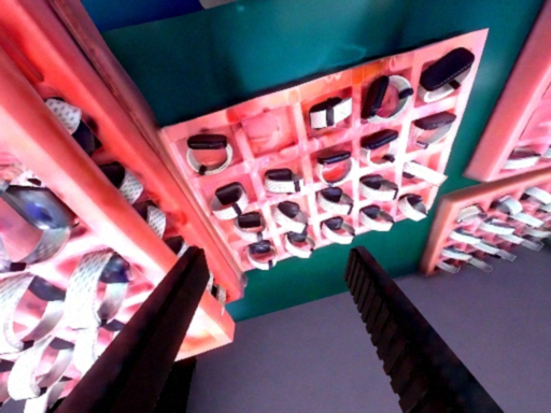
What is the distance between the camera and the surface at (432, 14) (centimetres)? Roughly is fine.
~25 centimetres
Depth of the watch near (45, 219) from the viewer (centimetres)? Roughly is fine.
~14 centimetres
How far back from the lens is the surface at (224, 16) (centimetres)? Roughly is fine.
~21 centimetres
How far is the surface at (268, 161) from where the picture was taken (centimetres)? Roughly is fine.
~28 centimetres
